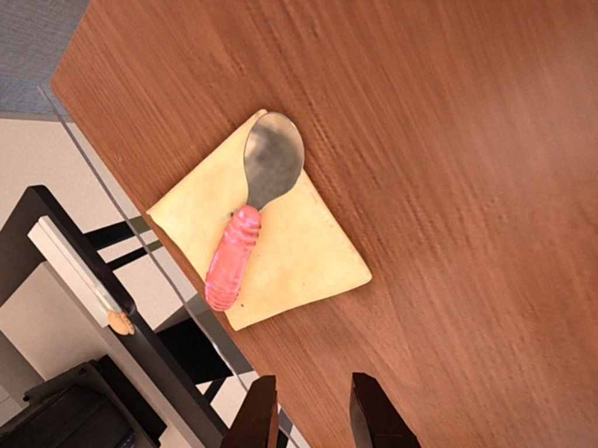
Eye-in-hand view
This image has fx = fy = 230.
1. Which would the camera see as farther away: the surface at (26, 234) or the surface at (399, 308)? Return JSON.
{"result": "surface at (26, 234)"}
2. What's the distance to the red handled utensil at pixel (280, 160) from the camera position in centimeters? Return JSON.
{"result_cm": 11.7}
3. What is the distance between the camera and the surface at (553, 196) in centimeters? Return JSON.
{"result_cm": 9.7}
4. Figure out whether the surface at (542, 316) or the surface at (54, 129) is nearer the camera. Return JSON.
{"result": "surface at (542, 316)"}
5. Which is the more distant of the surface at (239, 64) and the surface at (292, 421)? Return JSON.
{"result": "surface at (292, 421)"}
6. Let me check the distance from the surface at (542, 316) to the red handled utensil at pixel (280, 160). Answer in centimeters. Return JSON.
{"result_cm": 14.9}
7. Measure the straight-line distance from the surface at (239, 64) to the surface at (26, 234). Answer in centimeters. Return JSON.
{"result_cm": 29.1}
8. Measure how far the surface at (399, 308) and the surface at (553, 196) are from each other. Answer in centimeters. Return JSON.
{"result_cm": 8.5}
